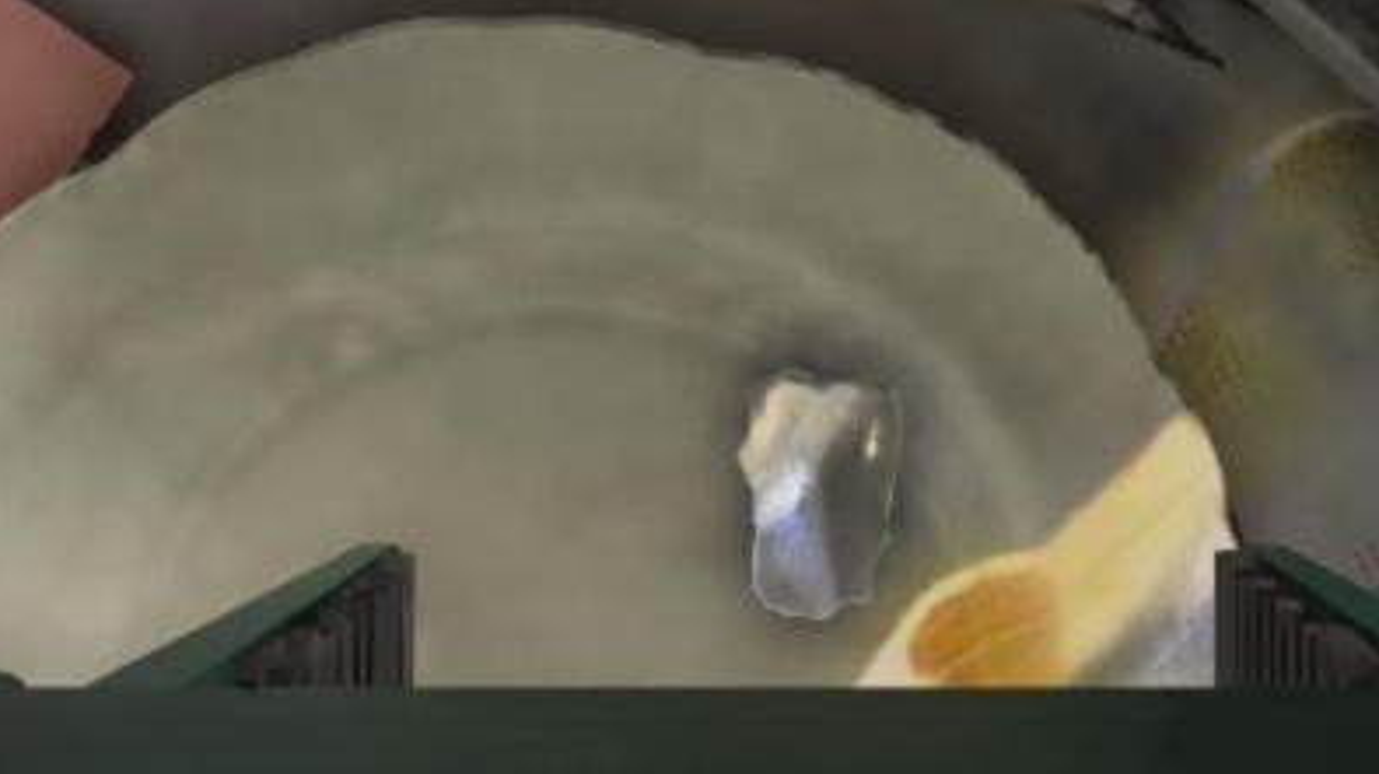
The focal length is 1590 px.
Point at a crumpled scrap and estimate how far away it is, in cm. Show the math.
Position in the image: (799, 422)
Opposite edges: (804, 616), (827, 379)
Size in pixels = sqrt((827 - 804)^2 + (616 - 379)^2) = 238 px
Physical size ≈ 4.1 cm
Distance from the camera = focal length * physical size / size in pixels = 1590 * 4.1 / 238 = 27.4 cm
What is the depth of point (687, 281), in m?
0.261
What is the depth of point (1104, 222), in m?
0.283
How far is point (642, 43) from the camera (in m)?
0.241
